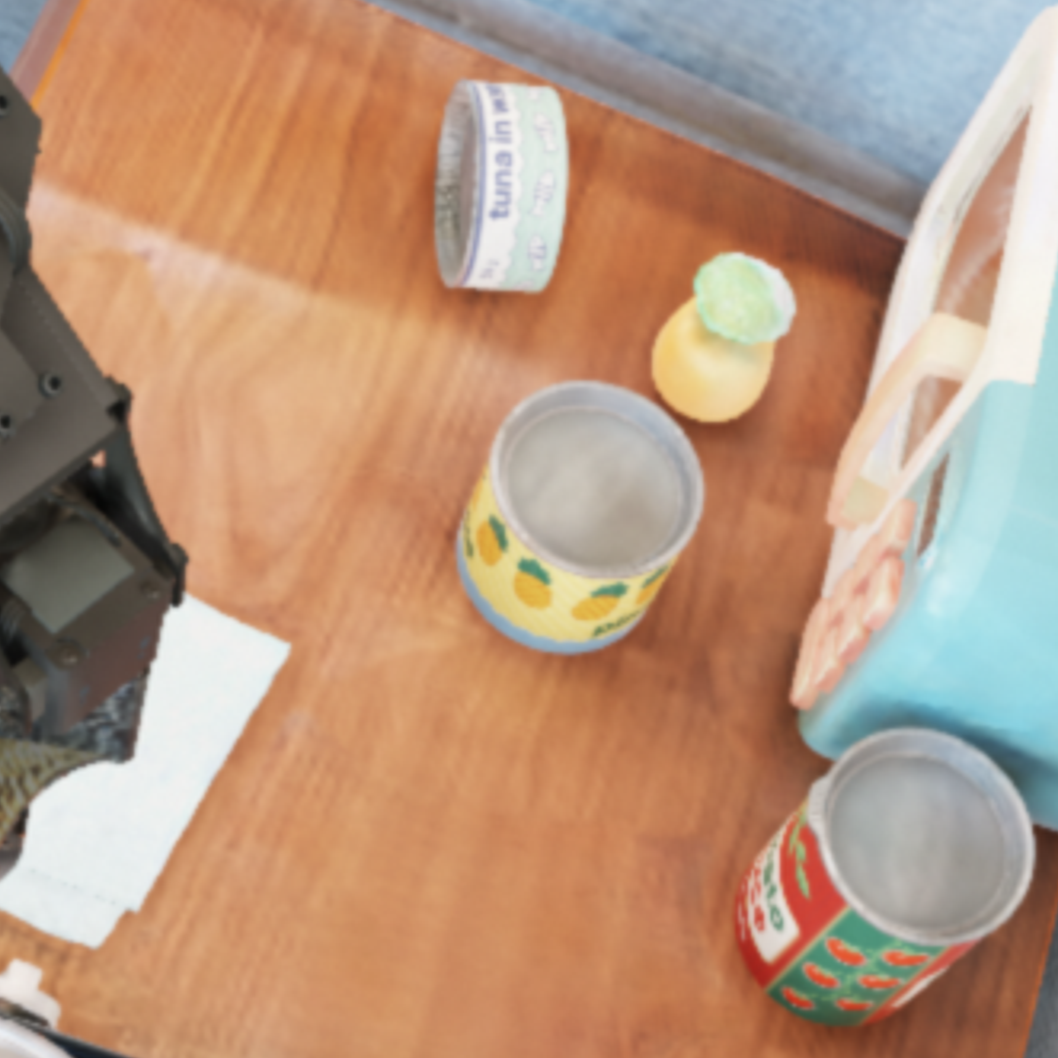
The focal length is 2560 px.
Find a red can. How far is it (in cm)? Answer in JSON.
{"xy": [813, 922], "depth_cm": 73.5}
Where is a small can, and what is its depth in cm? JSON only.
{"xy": [516, 193], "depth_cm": 79.9}
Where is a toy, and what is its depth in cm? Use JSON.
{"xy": [736, 353], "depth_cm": 82.8}
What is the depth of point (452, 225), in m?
0.85
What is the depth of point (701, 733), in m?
0.81
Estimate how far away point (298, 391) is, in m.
0.82
